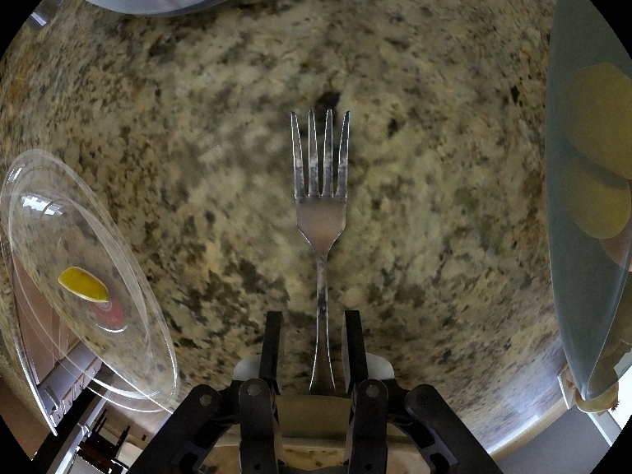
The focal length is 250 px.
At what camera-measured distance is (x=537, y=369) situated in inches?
7.36

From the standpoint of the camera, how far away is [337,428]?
0.386 ft

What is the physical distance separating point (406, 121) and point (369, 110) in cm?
2.0

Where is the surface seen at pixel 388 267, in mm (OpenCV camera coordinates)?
(42, 18, 139)

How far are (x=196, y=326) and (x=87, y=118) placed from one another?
17.0cm

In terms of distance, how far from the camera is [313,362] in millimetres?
164

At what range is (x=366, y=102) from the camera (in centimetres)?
11.1

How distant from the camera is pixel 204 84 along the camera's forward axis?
106 millimetres

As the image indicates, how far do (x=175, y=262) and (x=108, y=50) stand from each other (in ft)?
0.518

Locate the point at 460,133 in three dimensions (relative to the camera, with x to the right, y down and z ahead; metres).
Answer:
(0.080, -0.057, 0.114)

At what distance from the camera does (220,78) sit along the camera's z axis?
4.16 inches

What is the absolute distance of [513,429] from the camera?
0.250 metres

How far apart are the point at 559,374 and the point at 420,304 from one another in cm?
24.9

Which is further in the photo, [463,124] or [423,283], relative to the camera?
[423,283]

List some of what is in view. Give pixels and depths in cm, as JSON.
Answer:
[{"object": "clear plastic lid", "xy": [72, 216], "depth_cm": 12.7}, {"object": "silver fork", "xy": [316, 210], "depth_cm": 12.7}, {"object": "lemon slice", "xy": [81, 276], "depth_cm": 13.1}]

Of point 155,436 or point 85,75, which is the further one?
point 85,75

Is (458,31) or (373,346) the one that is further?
(373,346)

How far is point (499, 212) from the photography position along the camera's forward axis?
0.420ft
